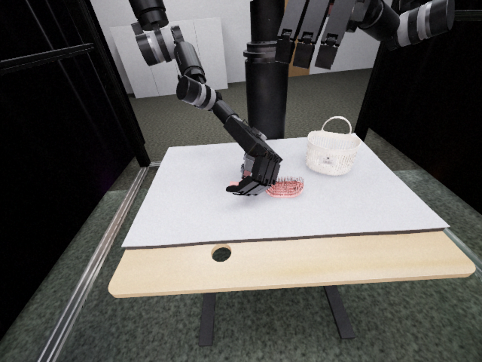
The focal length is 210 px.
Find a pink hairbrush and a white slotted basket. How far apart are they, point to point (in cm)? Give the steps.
Pink hairbrush: pixel (284, 192), depth: about 61.4 cm
White slotted basket: pixel (327, 163), depth: about 64.7 cm
Gap in the image plane: about 17.0 cm
Depth gap = 64.7 - 61.4 = 3.3 cm
Total distance = sqrt(gap in the image plane^2 + depth gap^2) = sqrt(17.0^2 + 3.3^2) = 17.3 cm
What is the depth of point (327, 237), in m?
0.52
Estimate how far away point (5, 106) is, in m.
1.03
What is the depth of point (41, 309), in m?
1.06
